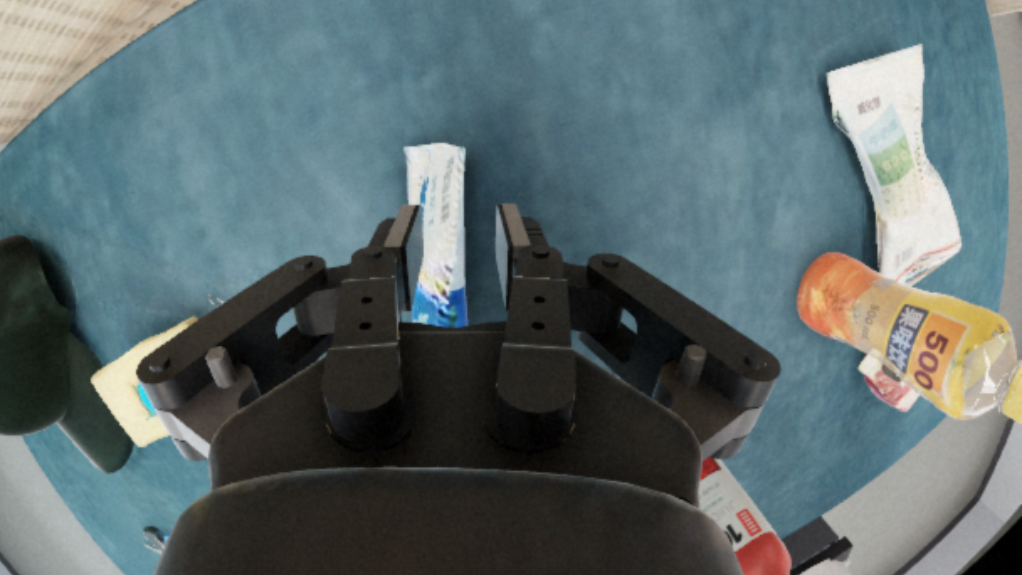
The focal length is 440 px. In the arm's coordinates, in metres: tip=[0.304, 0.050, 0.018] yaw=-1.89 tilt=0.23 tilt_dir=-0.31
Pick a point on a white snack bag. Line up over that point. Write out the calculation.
White snack bag: at (868, 115)
Spot straight below the gripper: (461, 207)
Error right in the image ~ 0.308 m
Error up in the image ~ 0.072 m
Image right, in the arm's axes = (cos(yaw), sin(yaw)) = (cos(-1.89), sin(-1.89)) = (-0.314, -0.949)
Image up, in the arm's axes = (-sin(yaw), cos(yaw)) = (0.949, -0.314)
Move = error right * image right + error up * image up = 0.308 * (-0.314, -0.949) + 0.072 * (0.949, -0.314) = (-0.028, -0.315) m
Target = tip + move = (0.304, 0.050) + (-0.028, -0.315) = (0.276, -0.265) m
Length of the move = sqrt((-0.028)**2 + (-0.315)**2) = 0.316 m
Lined up to begin with (within 0.02 m)? 0.316 >= 0.02, so no
